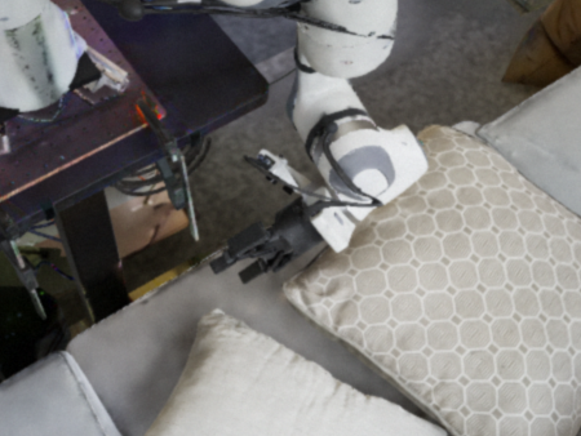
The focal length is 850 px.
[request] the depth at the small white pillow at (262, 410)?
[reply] approx. 117 centimeters
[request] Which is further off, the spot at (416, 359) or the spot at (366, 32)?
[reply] the spot at (416, 359)
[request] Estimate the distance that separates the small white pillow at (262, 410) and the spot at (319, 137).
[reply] approx. 39 centimeters
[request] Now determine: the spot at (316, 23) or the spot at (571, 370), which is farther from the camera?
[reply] the spot at (571, 370)
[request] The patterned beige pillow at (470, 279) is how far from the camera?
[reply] approx. 128 centimeters
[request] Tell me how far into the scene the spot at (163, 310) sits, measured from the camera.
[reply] approx. 141 centimeters
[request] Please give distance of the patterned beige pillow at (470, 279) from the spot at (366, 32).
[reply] approx. 52 centimeters
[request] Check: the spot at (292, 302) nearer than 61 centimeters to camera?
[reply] no
